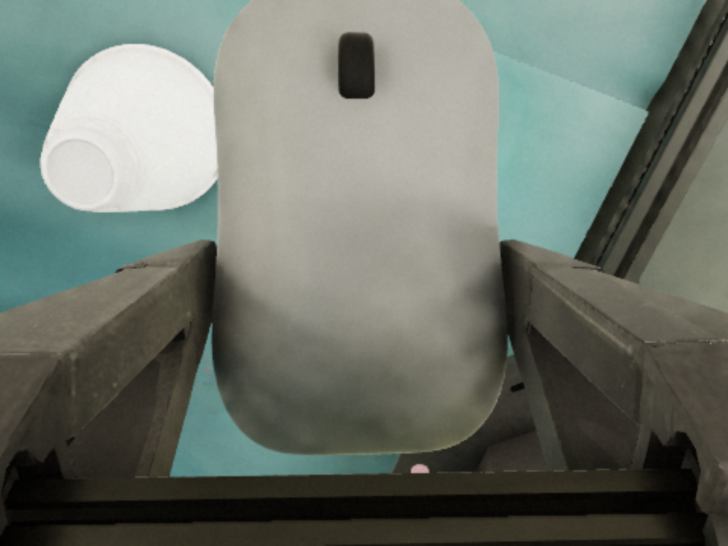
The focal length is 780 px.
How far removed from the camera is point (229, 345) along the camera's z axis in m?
0.148

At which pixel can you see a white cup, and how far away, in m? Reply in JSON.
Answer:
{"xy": [129, 140], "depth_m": 0.318}

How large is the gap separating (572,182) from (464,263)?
0.254 m

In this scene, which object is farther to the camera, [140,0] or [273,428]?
[140,0]

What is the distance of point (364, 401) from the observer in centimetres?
14.4

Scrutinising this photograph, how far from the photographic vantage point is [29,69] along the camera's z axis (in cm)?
38.0

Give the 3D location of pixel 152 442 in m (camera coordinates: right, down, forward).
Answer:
(-0.034, 0.027, 0.127)

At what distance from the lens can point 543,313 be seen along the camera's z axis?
132 millimetres

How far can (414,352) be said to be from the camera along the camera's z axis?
141 mm

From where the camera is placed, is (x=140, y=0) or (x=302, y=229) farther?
(x=140, y=0)

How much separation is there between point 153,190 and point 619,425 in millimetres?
256

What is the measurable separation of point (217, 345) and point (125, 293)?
1.37 inches

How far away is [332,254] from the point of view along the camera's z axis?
0.140 m

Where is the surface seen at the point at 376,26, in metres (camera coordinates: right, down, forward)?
(0.003, -0.050, 0.157)

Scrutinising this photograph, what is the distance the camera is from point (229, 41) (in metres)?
0.163

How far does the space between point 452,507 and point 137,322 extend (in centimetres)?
5.5

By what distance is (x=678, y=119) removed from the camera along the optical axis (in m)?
0.345

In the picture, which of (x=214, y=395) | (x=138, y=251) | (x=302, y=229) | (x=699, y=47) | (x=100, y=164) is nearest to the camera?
(x=302, y=229)
